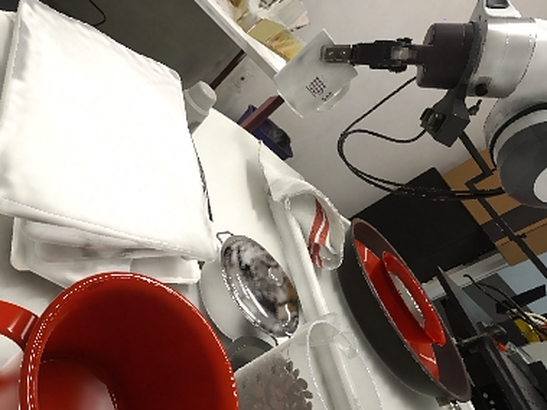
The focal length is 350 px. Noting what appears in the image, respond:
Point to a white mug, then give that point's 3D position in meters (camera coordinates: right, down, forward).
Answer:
(324, 81), at (0.063, -0.172, 0.513)

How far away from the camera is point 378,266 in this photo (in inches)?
23.08

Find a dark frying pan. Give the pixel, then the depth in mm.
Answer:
(456,387), 575 mm

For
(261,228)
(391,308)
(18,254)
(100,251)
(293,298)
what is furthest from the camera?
(391,308)

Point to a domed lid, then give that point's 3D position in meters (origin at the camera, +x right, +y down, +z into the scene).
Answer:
(266,275), at (-0.010, 0.064, 0.311)

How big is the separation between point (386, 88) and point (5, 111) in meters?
2.332

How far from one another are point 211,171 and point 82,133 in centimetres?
25.3

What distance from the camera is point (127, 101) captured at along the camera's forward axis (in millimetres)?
239

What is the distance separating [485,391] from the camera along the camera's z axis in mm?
797

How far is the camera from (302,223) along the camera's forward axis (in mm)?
479

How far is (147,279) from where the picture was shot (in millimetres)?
151

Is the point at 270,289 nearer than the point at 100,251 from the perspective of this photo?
No

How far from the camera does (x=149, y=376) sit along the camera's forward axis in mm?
177

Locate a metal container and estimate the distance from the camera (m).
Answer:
(214, 295), 0.281 m

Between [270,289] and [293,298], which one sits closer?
[270,289]

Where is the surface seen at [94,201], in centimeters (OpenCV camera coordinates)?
(-9.9, -0.1, 17.7)

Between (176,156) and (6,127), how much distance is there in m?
0.120

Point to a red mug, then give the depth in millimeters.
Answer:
(94, 389), 177 millimeters

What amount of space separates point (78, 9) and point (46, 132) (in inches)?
74.85

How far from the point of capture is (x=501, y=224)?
1373 mm

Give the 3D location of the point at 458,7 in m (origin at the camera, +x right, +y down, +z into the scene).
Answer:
(0.923, -1.014, 2.011)

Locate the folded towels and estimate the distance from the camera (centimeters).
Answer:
(108, 143), 20.7 centimeters

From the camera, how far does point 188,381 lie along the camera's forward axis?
165mm
